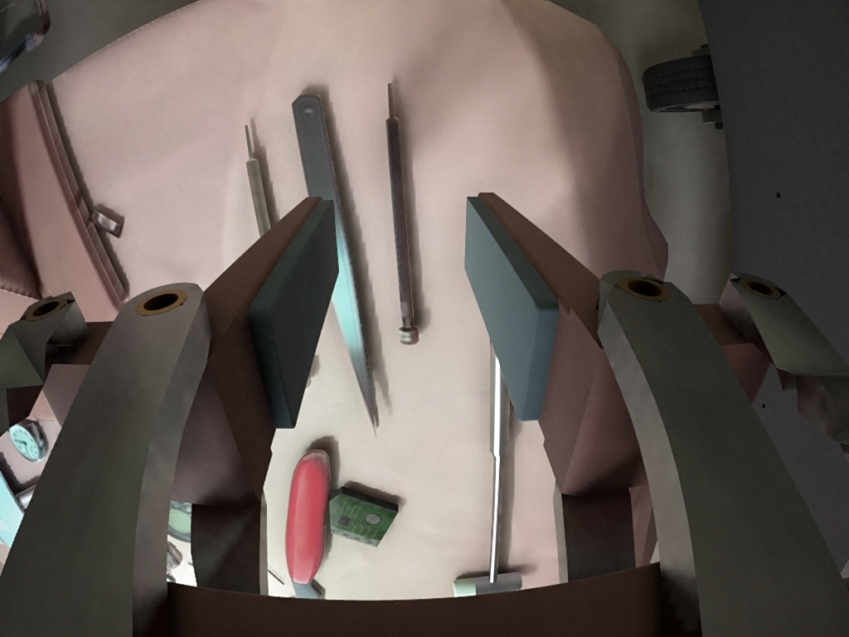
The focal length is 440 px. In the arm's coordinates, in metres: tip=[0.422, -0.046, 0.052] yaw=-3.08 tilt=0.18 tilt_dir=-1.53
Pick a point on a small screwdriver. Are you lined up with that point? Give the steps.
Small screwdriver: at (396, 173)
Where the gripper would land: (400, 224)
Gap right in the picture ~ -0.001 m
Gap up in the picture ~ 0.015 m
Picture right, in the arm's axes = (cos(yaw), sin(yaw)) = (cos(-3.08), sin(-3.08)) = (-0.998, -0.062)
Picture up, in the arm's axes = (-sin(yaw), cos(yaw)) = (0.062, -0.998)
Move = gap right * picture right + gap up * picture up = -0.001 * (-0.998, -0.062) + 0.015 * (0.062, -0.998) = (0.002, -0.015) m
Target = tip + move = (0.422, -0.046) + (0.002, -0.015) = (0.424, -0.061) m
Distance to move = sqrt(0.002**2 + (-0.015)**2) = 0.015 m
Lined up (within 0.02 m)? 0.015 < 0.02, so yes
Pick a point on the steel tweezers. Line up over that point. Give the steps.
Steel tweezers: at (312, 141)
Where the gripper would land: (400, 224)
Gap right in the picture ~ -0.026 m
Gap up in the picture ~ 0.027 m
Picture right, in the arm's axes = (cos(yaw), sin(yaw)) = (cos(-3.08), sin(-3.08)) = (-0.998, -0.062)
Picture up, in the arm's axes = (-sin(yaw), cos(yaw)) = (0.062, -0.998)
Move = gap right * picture right + gap up * picture up = -0.026 * (-0.998, -0.062) + 0.027 * (0.062, -0.998) = (0.028, -0.025) m
Target = tip + move = (0.422, -0.046) + (0.028, -0.025) = (0.450, -0.071) m
Distance to move = sqrt(0.028**2 + (-0.025)**2) = 0.038 m
Lined up before moving (within 0.02 m)? 0.038 >= 0.02, so no
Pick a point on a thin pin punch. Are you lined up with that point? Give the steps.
Thin pin punch: at (256, 182)
Where the gripper would land: (400, 224)
Gap right in the picture ~ -0.044 m
Gap up in the picture ~ 0.015 m
Picture right, in the arm's axes = (cos(yaw), sin(yaw)) = (cos(-3.08), sin(-3.08)) = (-0.998, -0.062)
Picture up, in the arm's axes = (-sin(yaw), cos(yaw)) = (0.062, -0.998)
Move = gap right * picture right + gap up * picture up = -0.044 * (-0.998, -0.062) + 0.015 * (0.062, -0.998) = (0.045, -0.012) m
Target = tip + move = (0.422, -0.046) + (0.045, -0.012) = (0.467, -0.058) m
Distance to move = sqrt(0.045**2 + (-0.012)**2) = 0.047 m
Lined up (within 0.02 m)? 0.047 >= 0.02, so no
